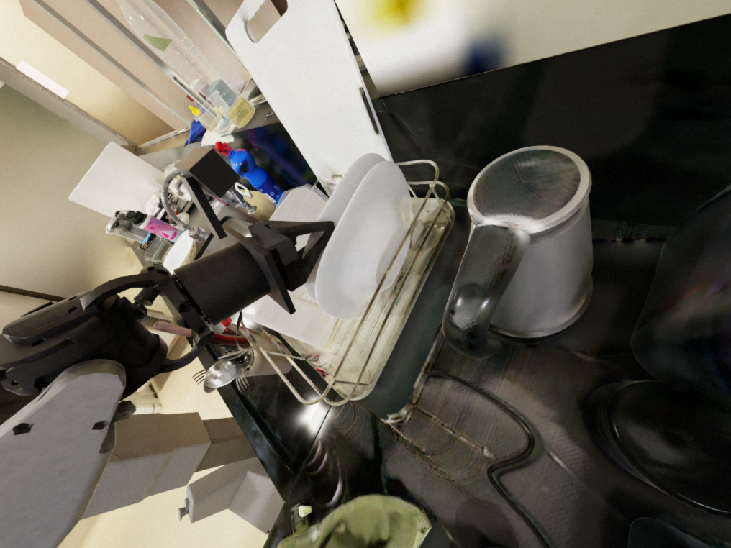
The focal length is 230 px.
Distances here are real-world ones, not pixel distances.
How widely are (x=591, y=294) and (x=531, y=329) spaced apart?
0.080 metres

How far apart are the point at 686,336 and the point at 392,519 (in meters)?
0.376

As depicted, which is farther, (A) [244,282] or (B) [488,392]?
(B) [488,392]

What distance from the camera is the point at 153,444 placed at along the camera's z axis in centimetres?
70.4

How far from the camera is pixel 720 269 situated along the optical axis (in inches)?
6.65

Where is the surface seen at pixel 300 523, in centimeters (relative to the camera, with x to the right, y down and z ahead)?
(-10.7, 40.7, 38.3)

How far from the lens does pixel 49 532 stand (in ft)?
0.488

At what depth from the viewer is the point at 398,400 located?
15.32 inches

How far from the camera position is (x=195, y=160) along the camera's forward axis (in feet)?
0.529

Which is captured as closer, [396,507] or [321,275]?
[321,275]

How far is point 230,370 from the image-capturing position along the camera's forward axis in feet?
1.287

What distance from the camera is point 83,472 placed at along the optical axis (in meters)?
0.149

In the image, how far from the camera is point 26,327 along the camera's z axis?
13.5 cm

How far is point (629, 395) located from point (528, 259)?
0.184 m

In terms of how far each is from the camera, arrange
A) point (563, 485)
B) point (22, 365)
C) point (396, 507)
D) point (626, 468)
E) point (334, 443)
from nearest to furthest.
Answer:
point (22, 365), point (626, 468), point (563, 485), point (396, 507), point (334, 443)

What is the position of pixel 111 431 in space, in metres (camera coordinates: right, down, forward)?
(-0.182, 0.112, 0.168)

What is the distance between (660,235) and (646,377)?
0.183 metres

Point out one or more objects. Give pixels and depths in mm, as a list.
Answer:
- drying rack [355,350]: 433 mm
- pink water bottle [167,233]: 1154 mm
- white cutting board [310,44]: 317 mm
- blue cleaner bottle [246,160]: 642 mm
- white plate [358,236]: 284 mm
- steel kettle [525,278]: 203 mm
